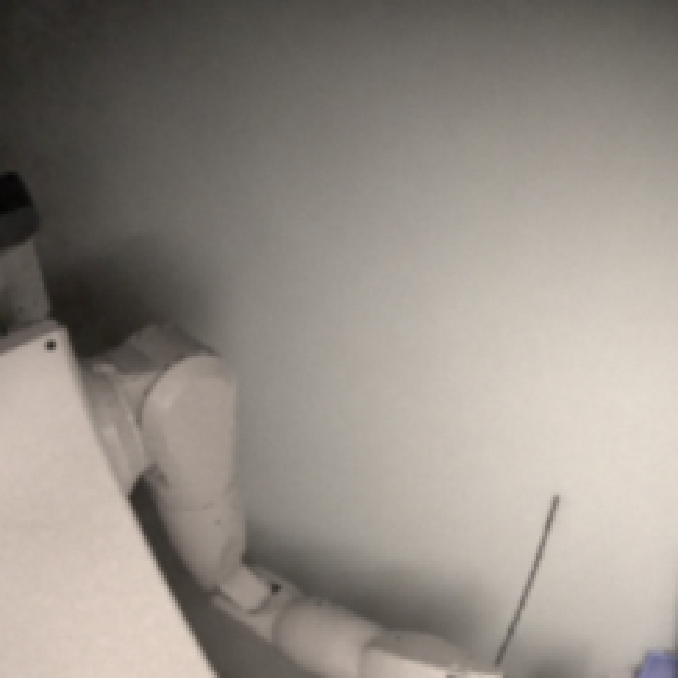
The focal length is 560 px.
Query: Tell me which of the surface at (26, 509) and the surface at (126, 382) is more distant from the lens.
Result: the surface at (126, 382)
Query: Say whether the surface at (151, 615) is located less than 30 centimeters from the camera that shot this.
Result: no
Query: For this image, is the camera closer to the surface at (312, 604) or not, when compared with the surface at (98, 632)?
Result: no
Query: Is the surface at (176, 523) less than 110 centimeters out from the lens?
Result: yes
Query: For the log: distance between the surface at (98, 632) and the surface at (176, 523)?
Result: ~25.6 centimeters
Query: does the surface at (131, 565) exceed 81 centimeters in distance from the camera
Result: no
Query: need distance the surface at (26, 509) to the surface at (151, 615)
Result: ~14.8 centimeters
